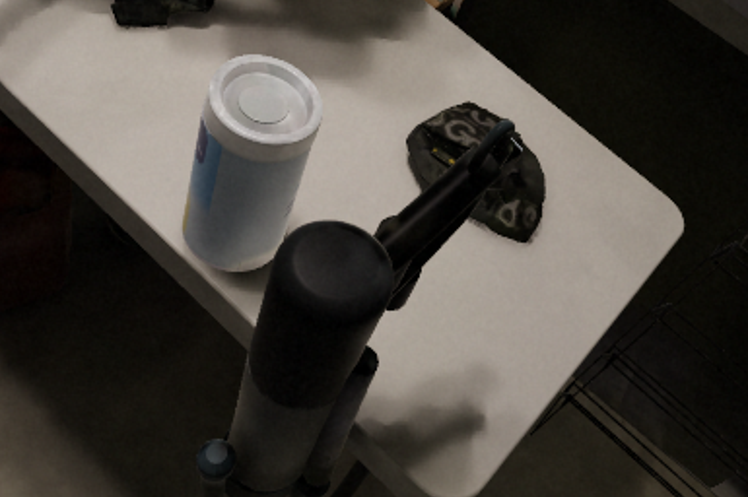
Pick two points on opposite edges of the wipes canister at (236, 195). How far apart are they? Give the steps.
True size ≈ 10.3 cm
Edges: (190, 182), (291, 212)
Size in the image = √((291 − 190)² + (212 − 182)²) = 105 px
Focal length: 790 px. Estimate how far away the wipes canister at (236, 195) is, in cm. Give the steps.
Distance from the camera = focal length × true size / size in the image = 790 × 10.3 / 105 = 77.5 cm
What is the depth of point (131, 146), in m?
0.892
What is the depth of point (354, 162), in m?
0.990
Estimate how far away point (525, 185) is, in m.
1.035
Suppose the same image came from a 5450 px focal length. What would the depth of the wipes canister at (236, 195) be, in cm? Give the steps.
Distance from the camera = focal length × true size / size in the image = 5450 × 10.3 / 105 = 534.6 cm
